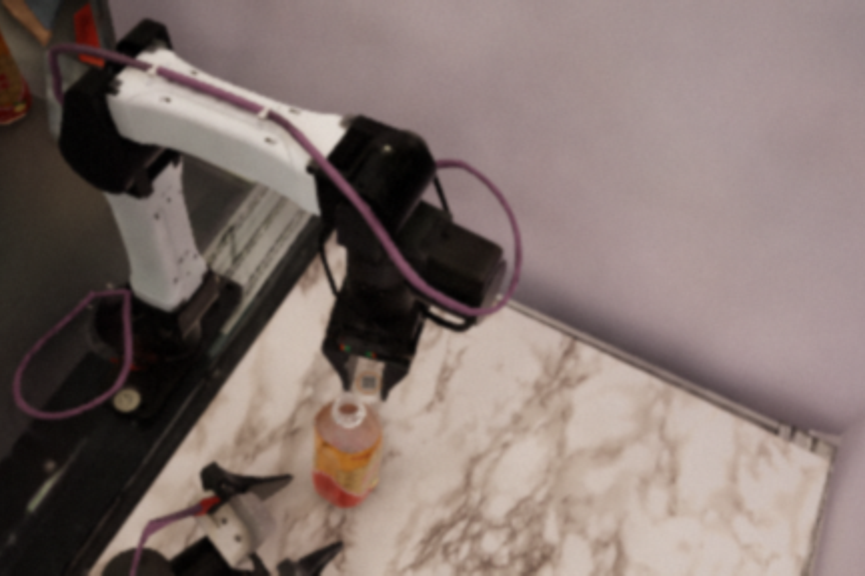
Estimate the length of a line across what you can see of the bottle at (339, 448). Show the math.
Real span: about 7.0 cm
Edges: (312, 447), (382, 452)
Apparent span = sqrt((382 - 312)^2 + (452 - 447)^2) = 70 px
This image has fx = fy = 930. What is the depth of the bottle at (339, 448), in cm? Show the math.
Depth = focal length * real span / apparent span = 930 * 7.0 / 70 = 93.0 cm
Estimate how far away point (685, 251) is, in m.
1.07
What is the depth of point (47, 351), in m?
1.07
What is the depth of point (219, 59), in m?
1.14
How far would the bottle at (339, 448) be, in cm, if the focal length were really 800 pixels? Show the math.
Depth = focal length * real span / apparent span = 800 * 7.0 / 70 = 80.0 cm
